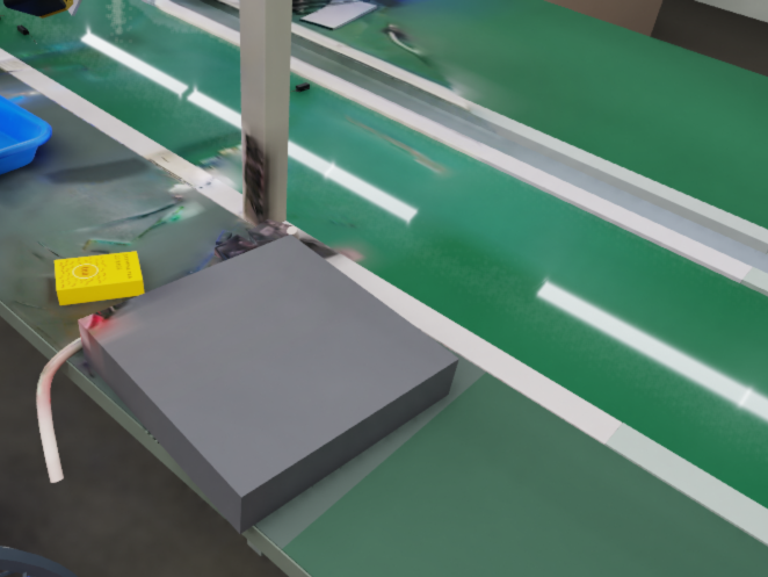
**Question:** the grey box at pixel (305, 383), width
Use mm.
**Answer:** 261 mm

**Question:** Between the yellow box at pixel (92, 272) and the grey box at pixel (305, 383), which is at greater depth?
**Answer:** the yellow box

